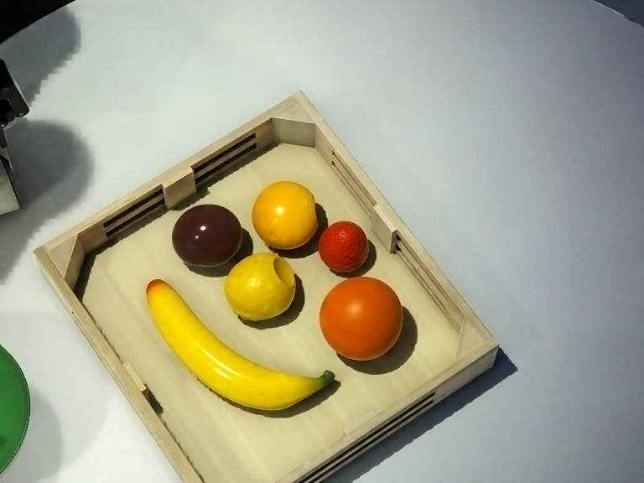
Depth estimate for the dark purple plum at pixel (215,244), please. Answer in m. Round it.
Its depth is about 1.5 m.

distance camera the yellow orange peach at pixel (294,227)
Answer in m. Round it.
Roughly 1.5 m from the viewpoint.

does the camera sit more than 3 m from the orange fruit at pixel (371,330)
No.

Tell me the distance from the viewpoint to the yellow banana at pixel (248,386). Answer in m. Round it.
It's roughly 1.4 m from the lens.

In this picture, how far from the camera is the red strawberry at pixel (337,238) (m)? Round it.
The depth is 1.5 m.

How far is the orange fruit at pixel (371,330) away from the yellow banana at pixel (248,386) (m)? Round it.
Best guess: 0.1 m.

